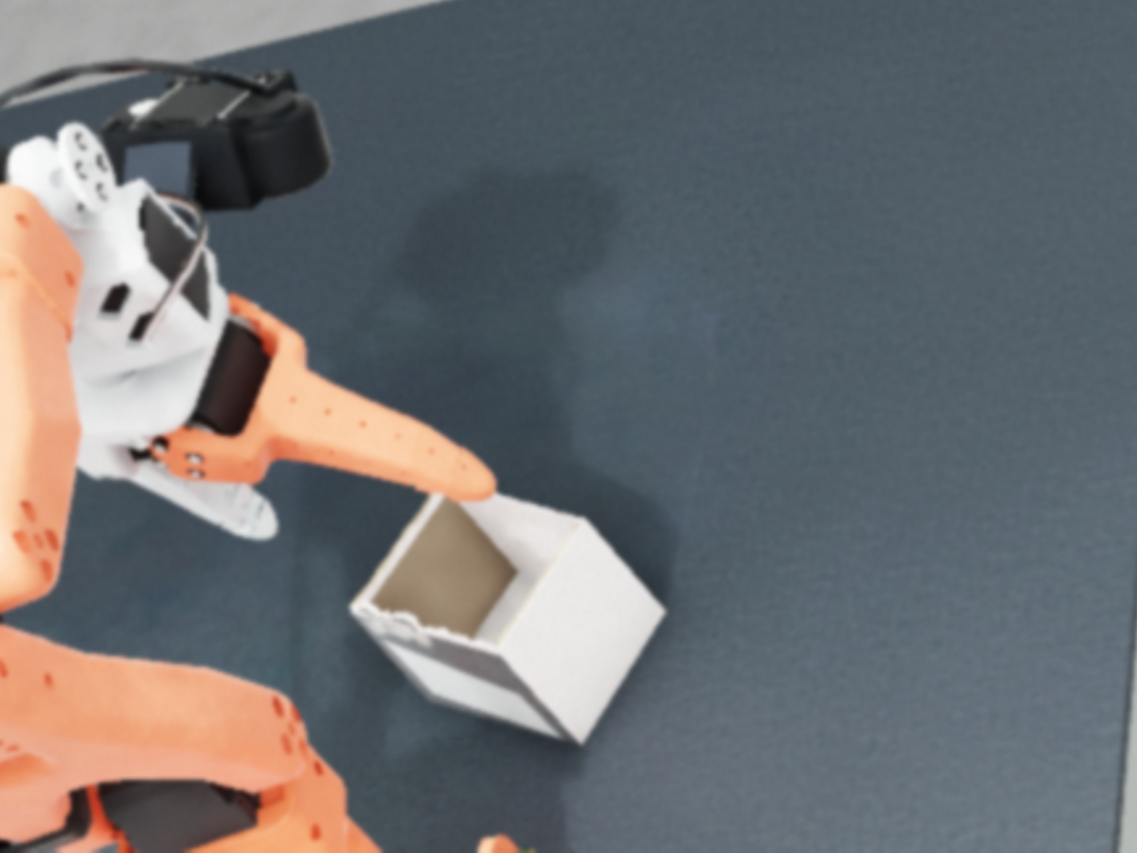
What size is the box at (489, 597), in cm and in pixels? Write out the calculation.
Physical span: about 7.8 cm
Opposite edges: (399, 540), (621, 682)
Apparent span = sqrt((621 - 399)^2 + (682 - 540)^2) = 264 px
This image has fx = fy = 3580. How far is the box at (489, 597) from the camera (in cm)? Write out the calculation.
Depth = focal length * physical span / apparent span = 3580 * 7.8 / 264 = 105.8 cm
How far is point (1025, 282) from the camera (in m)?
1.077
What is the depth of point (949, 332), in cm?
107.8
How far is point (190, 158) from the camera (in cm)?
98.9
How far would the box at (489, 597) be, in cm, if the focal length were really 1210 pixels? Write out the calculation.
Depth = focal length * physical span / apparent span = 1210 * 7.8 / 264 = 35.8 cm
